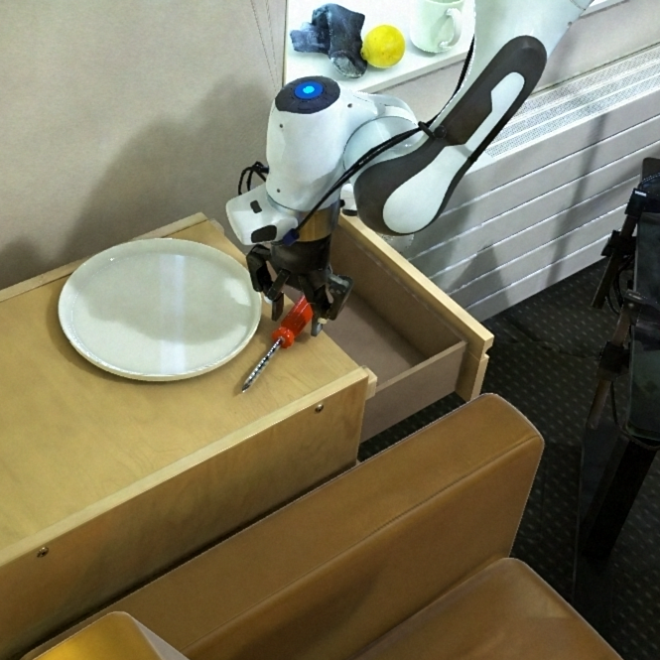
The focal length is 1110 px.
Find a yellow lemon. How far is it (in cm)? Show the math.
Location: (381, 50)
Endpoints: (383, 23), (383, 67)
Span in the image = 67 - 23 = 44 px
Real span: about 6.9 cm
Distance from the camera = focal length * real span / span in the image = 1110 * 6.9 / 44 = 174.1 cm
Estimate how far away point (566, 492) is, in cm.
223.9
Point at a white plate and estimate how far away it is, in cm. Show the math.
Location: (177, 321)
Endpoints: (58, 309), (261, 309)
Span in the image = 261 - 58 = 203 px
Real span: about 26.3 cm
Distance from the camera = focal length * real span / span in the image = 1110 * 26.3 / 203 = 143.8 cm
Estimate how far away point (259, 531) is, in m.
1.290
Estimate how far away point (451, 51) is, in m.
1.908
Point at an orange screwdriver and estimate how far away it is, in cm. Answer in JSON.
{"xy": [287, 330], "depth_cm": 142.6}
